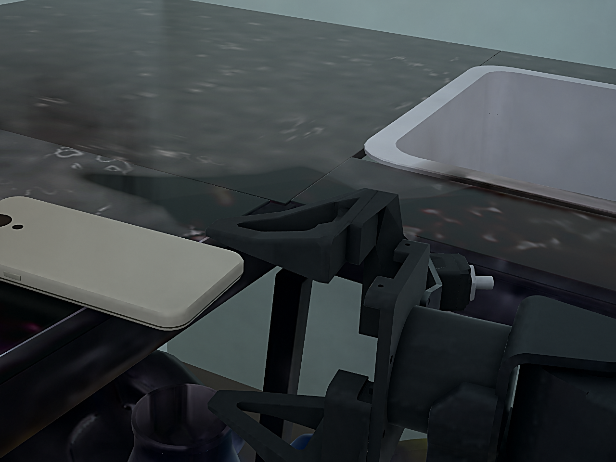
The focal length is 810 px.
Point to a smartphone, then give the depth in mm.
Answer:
(99, 261), 430 mm

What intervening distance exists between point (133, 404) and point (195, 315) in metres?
0.678

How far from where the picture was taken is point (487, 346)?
0.353m

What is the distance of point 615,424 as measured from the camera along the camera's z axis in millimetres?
314

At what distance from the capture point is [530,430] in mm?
348

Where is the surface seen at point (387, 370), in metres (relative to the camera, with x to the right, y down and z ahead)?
(0.034, 0.060, 0.350)

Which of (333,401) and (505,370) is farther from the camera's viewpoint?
(333,401)

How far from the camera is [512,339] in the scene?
1.140 feet

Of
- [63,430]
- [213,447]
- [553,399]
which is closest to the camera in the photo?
[553,399]

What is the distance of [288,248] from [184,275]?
92 millimetres

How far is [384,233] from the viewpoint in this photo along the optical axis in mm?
381

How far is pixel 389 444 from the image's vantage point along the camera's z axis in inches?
15.26

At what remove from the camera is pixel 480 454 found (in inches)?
13.72

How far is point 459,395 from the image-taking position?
0.341m

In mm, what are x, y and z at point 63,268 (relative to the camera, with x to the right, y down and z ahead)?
(-126, 19, 421)

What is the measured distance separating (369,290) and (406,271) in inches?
1.01

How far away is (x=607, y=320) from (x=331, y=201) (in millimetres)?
134

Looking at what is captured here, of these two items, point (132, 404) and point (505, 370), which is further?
point (132, 404)
